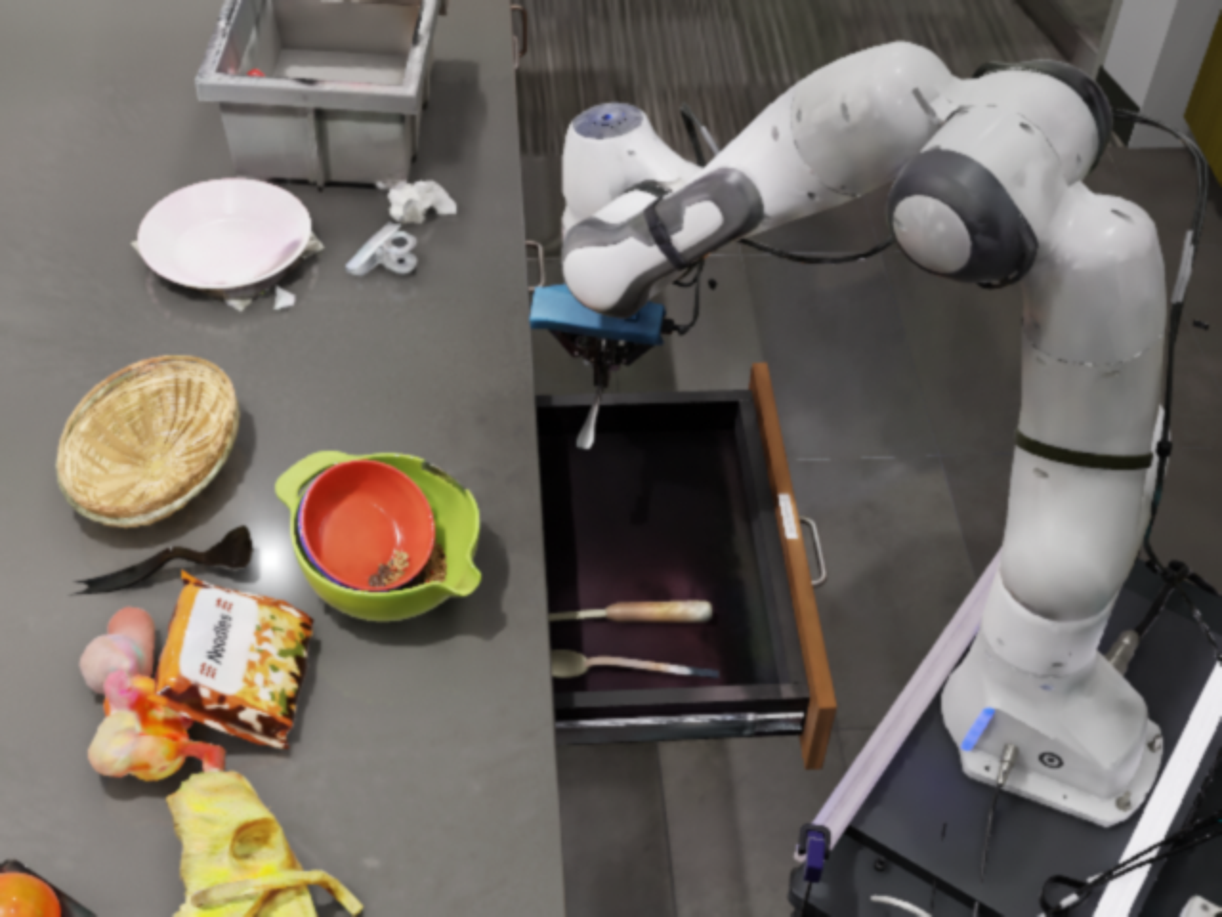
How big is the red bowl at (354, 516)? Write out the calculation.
True span ≈ 13.4 cm
Opposite edges: (301, 525), (434, 525)
Span in pixels = 434 - 301 = 133 px
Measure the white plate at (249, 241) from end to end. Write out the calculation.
True span ≈ 21.2 cm
Opposite edges: (137, 234), (311, 234)
Span in pixels = 311 - 137 = 174 px
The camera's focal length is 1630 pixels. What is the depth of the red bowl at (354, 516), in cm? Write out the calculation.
Depth = focal length · true span / span in pixels = 1630 · 13.4 / 133 = 164.2 cm
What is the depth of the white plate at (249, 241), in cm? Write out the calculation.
Depth = focal length · true span / span in pixels = 1630 · 21.2 / 174 = 198.6 cm
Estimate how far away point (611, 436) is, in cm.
201.0
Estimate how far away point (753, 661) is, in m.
1.784
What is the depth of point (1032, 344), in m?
1.296
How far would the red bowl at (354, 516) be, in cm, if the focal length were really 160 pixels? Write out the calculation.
Depth = focal length · true span / span in pixels = 160 · 13.4 / 133 = 16.1 cm
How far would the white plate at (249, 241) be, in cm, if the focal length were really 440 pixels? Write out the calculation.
Depth = focal length · true span / span in pixels = 440 · 21.2 / 174 = 53.6 cm
